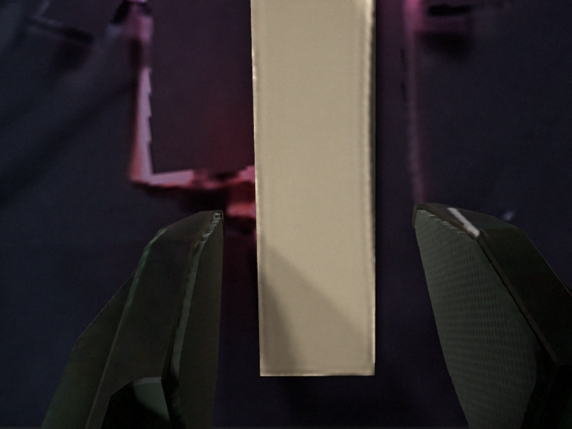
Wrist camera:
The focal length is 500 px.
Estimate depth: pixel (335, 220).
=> Its depth is about 116 millimetres.
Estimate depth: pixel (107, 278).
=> 119 millimetres.
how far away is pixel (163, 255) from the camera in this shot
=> It's about 72 millimetres away.
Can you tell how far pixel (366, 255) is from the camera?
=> Around 116 millimetres.
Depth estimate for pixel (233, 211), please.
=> Around 119 millimetres.
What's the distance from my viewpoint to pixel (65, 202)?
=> Roughly 118 millimetres.
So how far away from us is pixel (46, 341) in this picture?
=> Maybe 120 millimetres.
